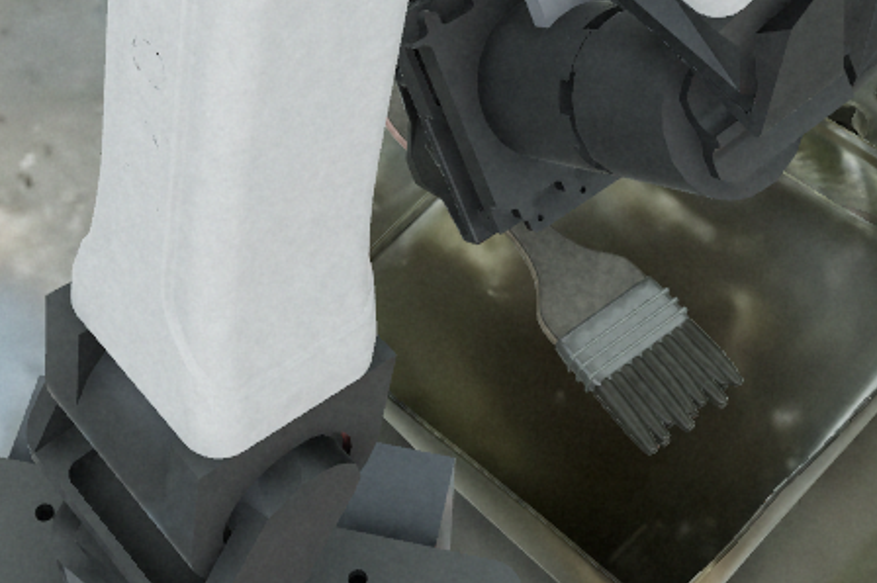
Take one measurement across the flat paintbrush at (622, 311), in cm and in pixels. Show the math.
Real span ≈ 4.7 cm
Endpoints: (564, 361), (657, 282)
Span in pixels = √((657 − 564)² + (361 − 282)²) = 122 px
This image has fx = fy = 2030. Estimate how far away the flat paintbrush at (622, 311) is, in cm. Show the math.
Depth = focal length × real span ÷ span in pixels = 2030 × 4.7 ÷ 122 = 78.2 cm
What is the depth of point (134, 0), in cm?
41.5
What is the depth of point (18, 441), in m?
0.654
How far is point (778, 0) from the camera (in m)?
0.548
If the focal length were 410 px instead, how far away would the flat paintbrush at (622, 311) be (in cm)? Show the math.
Depth = focal length × real span ÷ span in pixels = 410 × 4.7 ÷ 122 = 15.8 cm
